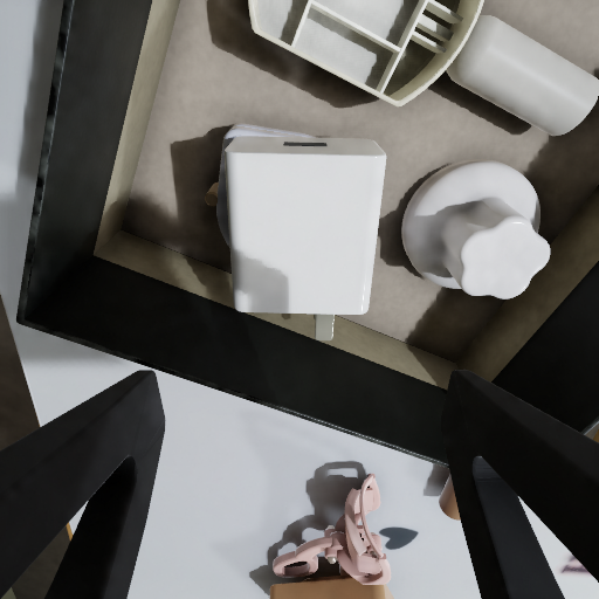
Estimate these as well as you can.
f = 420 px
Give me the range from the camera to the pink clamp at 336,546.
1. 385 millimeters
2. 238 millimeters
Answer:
2
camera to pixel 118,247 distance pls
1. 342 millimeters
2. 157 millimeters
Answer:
2
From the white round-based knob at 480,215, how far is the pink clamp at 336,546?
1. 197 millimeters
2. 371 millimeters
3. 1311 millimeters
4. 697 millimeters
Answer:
1
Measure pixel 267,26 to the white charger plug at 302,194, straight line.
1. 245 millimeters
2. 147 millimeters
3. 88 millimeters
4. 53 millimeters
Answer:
4
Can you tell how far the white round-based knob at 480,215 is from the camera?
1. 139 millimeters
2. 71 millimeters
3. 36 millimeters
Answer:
1
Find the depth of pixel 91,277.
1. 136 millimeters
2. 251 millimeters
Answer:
1
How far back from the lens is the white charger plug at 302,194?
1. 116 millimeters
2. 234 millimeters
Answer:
1
